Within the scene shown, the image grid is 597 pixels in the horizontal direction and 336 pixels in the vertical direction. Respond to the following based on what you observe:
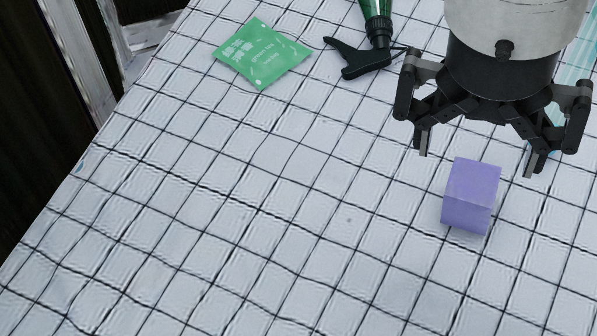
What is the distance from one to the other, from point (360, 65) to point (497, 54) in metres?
0.436

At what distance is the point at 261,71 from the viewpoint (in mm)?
871

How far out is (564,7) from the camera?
40.5cm

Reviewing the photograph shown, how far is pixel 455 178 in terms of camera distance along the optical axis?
70.6cm

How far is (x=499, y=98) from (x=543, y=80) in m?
0.031

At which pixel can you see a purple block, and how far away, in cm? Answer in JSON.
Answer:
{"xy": [481, 187], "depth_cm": 69.8}

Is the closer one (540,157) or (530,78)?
(530,78)

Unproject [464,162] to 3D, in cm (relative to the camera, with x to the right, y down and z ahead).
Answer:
(16.9, -0.6, 71.7)

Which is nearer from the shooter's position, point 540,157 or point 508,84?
point 508,84

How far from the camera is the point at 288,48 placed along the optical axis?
89.2cm

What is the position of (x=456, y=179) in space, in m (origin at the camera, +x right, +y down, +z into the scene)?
(0.158, 0.011, 0.705)

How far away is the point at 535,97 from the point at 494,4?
0.386 feet

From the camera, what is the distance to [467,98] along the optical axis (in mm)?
511

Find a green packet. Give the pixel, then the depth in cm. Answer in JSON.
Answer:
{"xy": [274, 52], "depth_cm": 88.3}

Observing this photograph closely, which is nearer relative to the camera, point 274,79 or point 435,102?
point 435,102

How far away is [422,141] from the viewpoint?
0.581 meters

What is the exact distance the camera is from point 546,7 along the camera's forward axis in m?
0.402

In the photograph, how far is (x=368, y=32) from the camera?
87.4 cm

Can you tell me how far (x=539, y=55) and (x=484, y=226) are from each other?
1.013ft
